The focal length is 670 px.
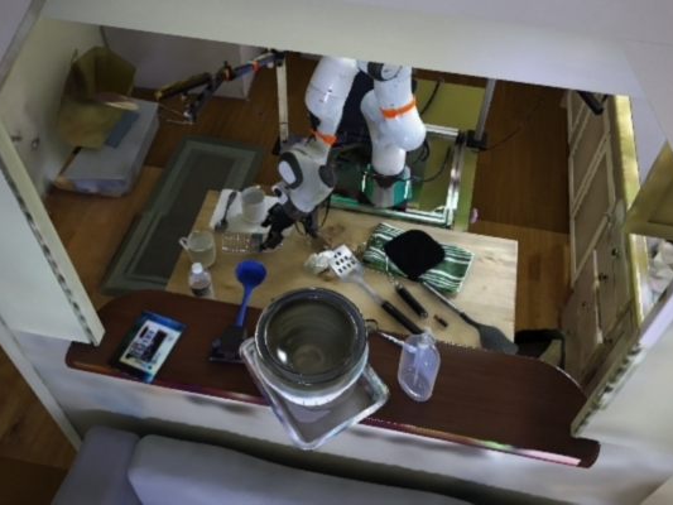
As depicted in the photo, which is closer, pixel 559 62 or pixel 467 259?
pixel 559 62

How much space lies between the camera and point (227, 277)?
208.1 centimetres

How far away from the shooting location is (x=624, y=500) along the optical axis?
184.2 centimetres

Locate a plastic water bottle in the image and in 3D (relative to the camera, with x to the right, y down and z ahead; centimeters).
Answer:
[245, 243], at (-28.6, -3.0, 210.6)

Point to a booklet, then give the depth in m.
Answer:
(163, 331), 1.766 m

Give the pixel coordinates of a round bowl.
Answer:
[312, 347]

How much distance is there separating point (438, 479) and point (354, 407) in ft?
1.704

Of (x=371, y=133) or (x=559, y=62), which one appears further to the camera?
(x=371, y=133)

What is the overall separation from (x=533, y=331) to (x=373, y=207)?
0.721 meters

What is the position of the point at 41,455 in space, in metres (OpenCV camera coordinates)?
(-1.168, 0.801, 2.657)

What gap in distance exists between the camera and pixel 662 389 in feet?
4.529

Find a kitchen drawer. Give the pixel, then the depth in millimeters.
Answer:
[609,294], 2448 millimeters

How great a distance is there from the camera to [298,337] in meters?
1.647

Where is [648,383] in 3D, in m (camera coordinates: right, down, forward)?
(0.643, 0.269, 1.373)

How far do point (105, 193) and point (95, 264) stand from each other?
0.472 m

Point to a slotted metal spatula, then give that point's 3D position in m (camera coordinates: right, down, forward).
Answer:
[378,299], at (0.127, 0.144, 2.035)

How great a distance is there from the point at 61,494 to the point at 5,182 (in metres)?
1.036

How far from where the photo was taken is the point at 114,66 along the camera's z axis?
3.558 m

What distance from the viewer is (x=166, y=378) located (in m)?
1.687

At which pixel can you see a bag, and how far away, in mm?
(109,95), 3258 mm

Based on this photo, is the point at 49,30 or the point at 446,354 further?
the point at 49,30

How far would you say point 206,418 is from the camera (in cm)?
197.3

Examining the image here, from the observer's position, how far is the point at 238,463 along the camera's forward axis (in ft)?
6.366
